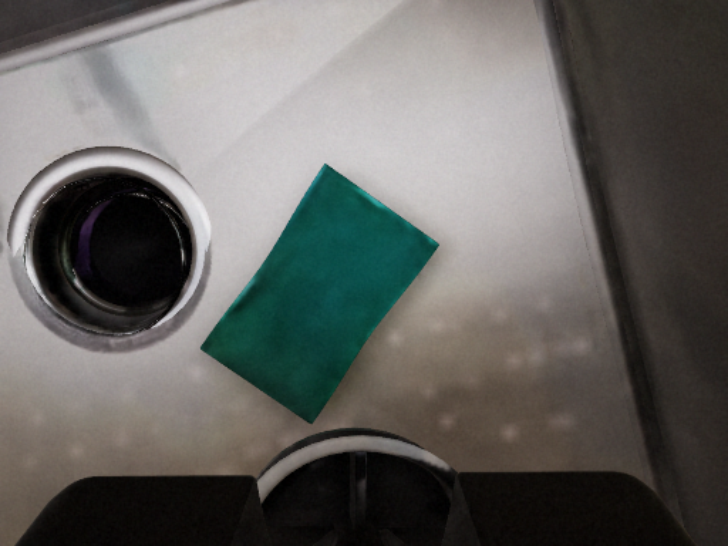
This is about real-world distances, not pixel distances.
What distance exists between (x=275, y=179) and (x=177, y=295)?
85mm

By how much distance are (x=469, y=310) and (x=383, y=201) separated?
2.95 inches

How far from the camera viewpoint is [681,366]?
0.676 ft

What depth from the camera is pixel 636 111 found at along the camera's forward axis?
0.19 metres

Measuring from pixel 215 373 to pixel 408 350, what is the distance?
0.356ft

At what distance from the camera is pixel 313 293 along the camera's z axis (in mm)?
223

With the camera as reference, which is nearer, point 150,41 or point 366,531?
point 366,531

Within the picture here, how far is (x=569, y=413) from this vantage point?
247 millimetres

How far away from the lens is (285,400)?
22.8 cm

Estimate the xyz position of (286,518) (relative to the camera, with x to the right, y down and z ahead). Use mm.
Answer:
(-27, 85, 158)

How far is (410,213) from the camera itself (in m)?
0.24

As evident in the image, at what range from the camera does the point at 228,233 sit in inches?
9.77

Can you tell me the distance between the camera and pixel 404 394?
0.25 meters

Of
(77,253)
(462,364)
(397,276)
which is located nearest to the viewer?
(397,276)

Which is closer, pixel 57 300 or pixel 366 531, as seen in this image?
pixel 366 531

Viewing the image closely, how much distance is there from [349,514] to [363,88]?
0.20 metres

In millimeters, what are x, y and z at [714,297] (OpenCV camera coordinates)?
(137, 10, 177)

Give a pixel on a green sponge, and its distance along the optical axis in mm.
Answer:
(350, 286), 223 mm
